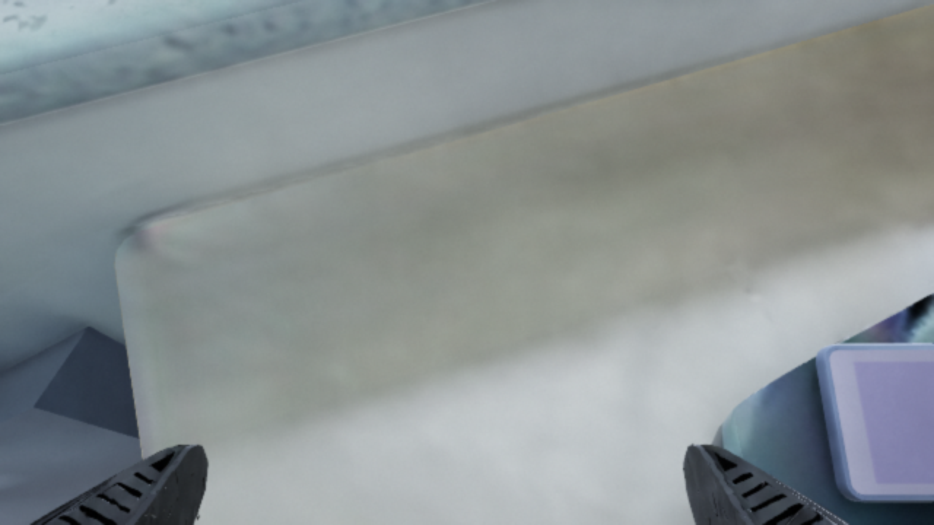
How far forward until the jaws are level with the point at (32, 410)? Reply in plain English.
The point at (32, 410) is 21.1 cm ahead.
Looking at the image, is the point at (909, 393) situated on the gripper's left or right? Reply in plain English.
Should be right.
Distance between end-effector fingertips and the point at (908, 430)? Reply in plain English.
Estimated at 28.6 cm.
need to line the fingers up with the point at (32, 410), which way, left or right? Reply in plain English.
Pretty sure it's left.
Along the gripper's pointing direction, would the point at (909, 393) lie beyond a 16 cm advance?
nope
